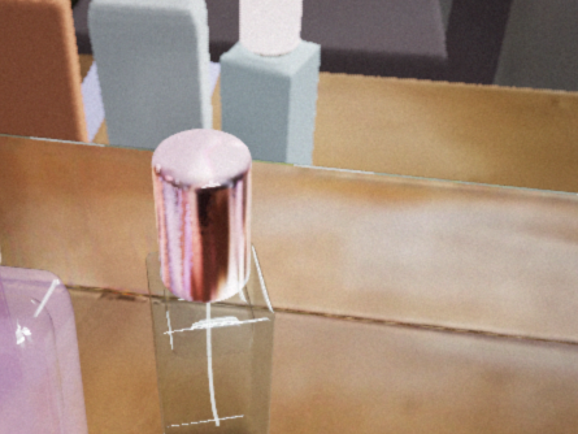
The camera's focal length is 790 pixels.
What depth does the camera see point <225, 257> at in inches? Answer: Approximately 6.1 in.
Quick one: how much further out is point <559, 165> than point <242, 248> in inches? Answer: Approximately 2.0 in.
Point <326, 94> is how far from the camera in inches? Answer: Approximately 7.9 in.
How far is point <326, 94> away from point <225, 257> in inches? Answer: Approximately 2.5 in.
